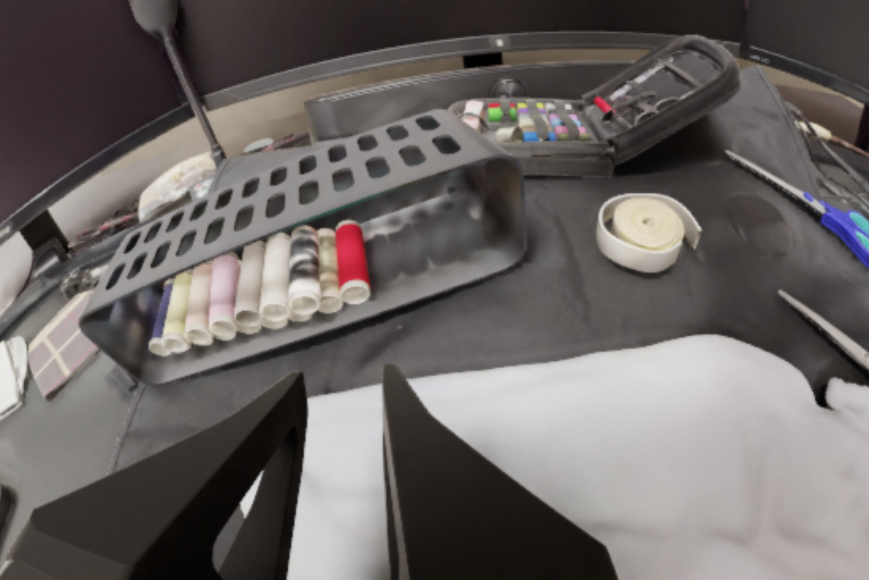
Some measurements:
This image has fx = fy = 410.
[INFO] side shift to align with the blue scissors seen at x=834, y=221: 37.3 cm to the right
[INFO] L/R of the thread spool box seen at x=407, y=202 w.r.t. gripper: right
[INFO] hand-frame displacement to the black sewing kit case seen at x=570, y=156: 14.1 cm to the right / 3.8 cm up / 19.2 cm forward
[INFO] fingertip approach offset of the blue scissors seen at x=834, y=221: 10.5 cm
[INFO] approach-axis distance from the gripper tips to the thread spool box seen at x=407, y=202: 19.2 cm
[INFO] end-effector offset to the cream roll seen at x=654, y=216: 16.9 cm to the right / 1.7 cm up / 11.9 cm forward
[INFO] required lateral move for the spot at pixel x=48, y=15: left
